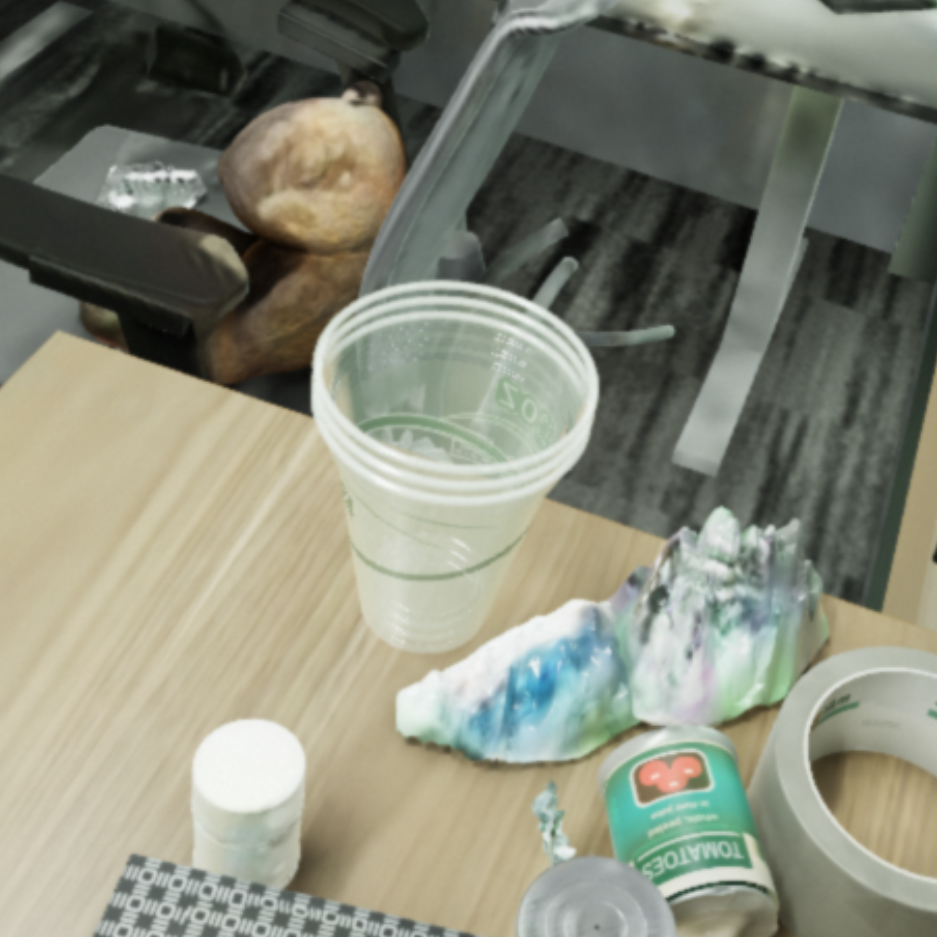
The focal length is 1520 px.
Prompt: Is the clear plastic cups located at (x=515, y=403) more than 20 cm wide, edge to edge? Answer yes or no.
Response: No.

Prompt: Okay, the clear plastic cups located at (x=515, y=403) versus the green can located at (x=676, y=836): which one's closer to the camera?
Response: The green can.

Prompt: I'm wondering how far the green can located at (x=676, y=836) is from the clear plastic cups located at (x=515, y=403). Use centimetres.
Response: 16.6 cm.

